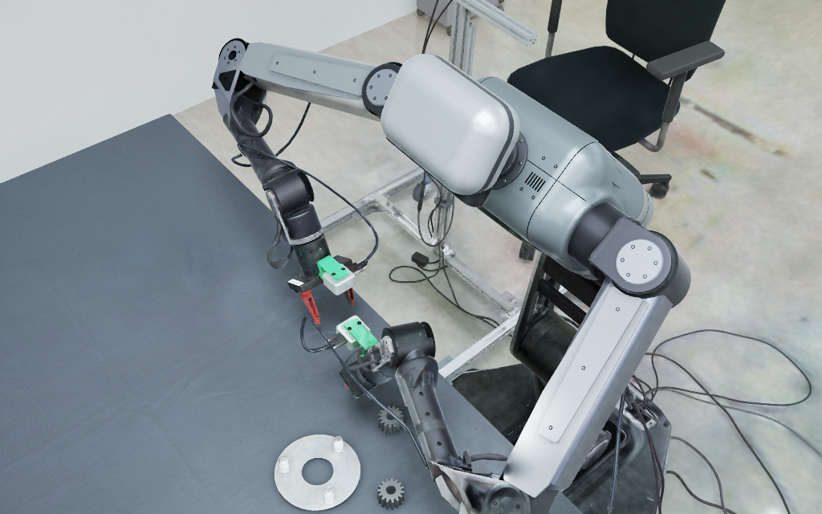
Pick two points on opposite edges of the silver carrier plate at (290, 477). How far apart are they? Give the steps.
Actual size ≈ 13.7 cm
Opposite edges: (274, 473), (360, 473)
Size in the image = 360 − 274 = 86 px
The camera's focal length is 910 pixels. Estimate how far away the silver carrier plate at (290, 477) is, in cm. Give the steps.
Depth = focal length × actual size ÷ size in the image = 910 × 13.7 ÷ 86 = 145.0 cm
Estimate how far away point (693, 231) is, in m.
3.18
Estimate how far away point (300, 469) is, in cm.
145.2
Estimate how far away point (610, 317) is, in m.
1.15
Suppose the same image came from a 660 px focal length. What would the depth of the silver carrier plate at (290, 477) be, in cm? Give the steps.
Depth = focal length × actual size ÷ size in the image = 660 × 13.7 ÷ 86 = 105.1 cm
